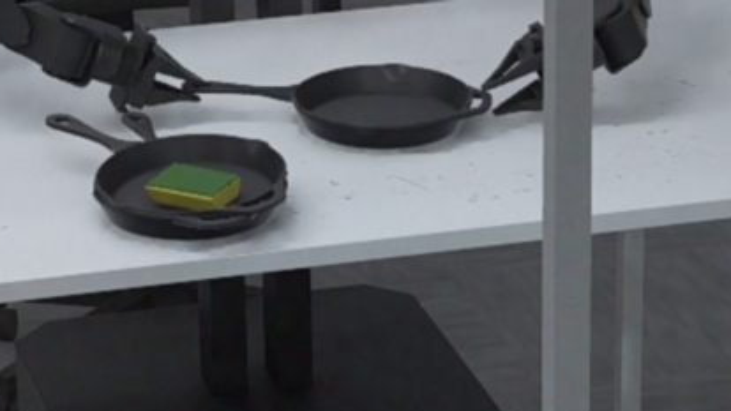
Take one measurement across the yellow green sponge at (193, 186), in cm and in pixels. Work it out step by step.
Actual span ~ 10.3 cm
Endpoints: (150, 179), (238, 194)
Span in the image = sqrt((238 - 150)**2 + (194 - 179)**2) = 89 px
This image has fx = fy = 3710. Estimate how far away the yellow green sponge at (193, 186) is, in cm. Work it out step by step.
Distance from the camera = focal length * actual span / span in the image = 3710 * 10.3 / 89 = 429.4 cm
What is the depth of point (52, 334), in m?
5.42
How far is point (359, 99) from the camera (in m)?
4.63
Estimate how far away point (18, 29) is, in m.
4.48
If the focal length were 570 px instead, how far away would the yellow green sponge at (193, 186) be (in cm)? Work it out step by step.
Distance from the camera = focal length * actual span / span in the image = 570 * 10.3 / 89 = 66.0 cm
